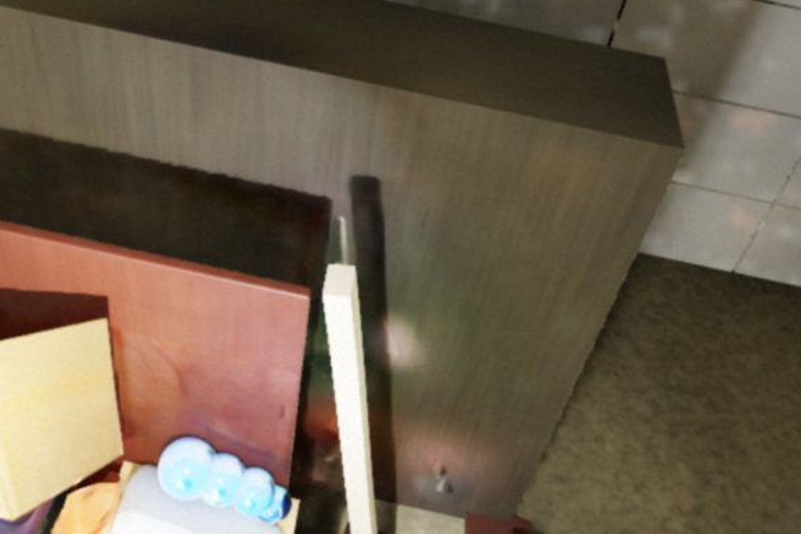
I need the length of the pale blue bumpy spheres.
1.2 feet
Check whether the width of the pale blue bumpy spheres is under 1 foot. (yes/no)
yes
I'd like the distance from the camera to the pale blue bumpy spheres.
6.6 feet
